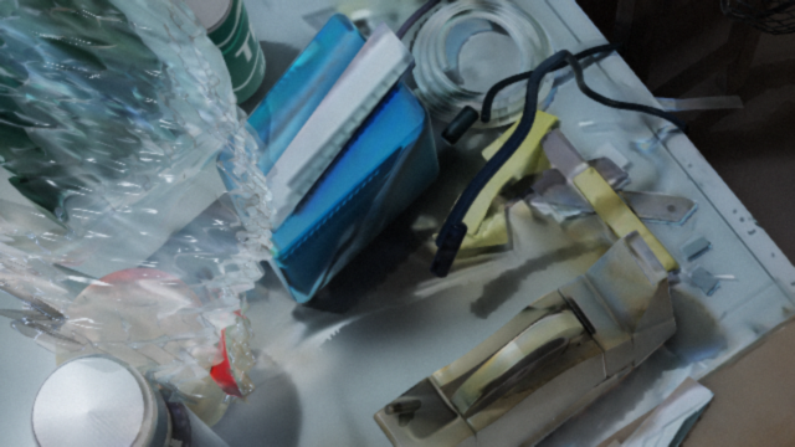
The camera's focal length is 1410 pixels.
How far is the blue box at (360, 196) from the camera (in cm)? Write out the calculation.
True span: about 14.9 cm
Edge pixels: (284, 286), (429, 117)
Span in the image = sqrt((429 - 284)^2 + (286 - 117)^2) = 223 px
Depth = focal length * true span / span in the image = 1410 * 14.9 / 223 = 94.2 cm
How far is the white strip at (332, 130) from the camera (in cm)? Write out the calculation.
True span: about 3.2 cm
Edge pixels: (311, 115), (349, 143)
Span in the image = sqrt((349 - 311)^2 + (143 - 115)^2) = 47 px
Depth = focal length * true span / span in the image = 1410 * 3.2 / 47 = 96.0 cm
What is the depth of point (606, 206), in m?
0.98
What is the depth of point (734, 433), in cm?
92.2
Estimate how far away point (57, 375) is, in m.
0.73
